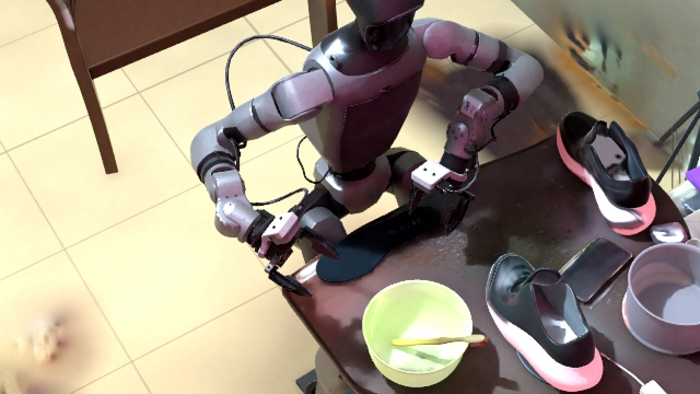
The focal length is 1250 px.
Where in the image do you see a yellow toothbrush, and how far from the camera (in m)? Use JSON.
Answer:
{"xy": [474, 338], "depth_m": 2.075}

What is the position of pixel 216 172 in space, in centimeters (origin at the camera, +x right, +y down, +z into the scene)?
(-22.7, -4.2, 211.7)

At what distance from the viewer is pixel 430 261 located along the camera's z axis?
230.4 centimetres

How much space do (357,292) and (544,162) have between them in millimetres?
473

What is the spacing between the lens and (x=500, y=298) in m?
2.18

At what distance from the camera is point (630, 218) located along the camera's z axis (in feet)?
7.49

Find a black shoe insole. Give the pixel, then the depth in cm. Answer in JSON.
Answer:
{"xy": [369, 255], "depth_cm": 231.2}

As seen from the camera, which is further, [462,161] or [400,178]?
[400,178]

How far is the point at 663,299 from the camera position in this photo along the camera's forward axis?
7.308 ft

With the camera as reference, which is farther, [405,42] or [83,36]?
[83,36]

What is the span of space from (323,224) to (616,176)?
566mm

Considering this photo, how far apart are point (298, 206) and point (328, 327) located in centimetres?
29.5

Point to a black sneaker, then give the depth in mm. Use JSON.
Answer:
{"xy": [523, 311], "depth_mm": 2110}

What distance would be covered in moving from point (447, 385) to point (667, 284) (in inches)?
17.73

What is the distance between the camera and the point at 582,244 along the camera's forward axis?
2.31m

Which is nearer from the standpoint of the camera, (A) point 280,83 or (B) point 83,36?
(A) point 280,83

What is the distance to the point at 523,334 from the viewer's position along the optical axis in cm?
213.0

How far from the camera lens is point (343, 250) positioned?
7.615ft

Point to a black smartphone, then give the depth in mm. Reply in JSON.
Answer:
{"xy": [605, 261], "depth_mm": 2276}

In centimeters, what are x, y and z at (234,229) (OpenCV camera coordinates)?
(-18.9, 5.3, 205.2)

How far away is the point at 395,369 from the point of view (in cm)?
205.6
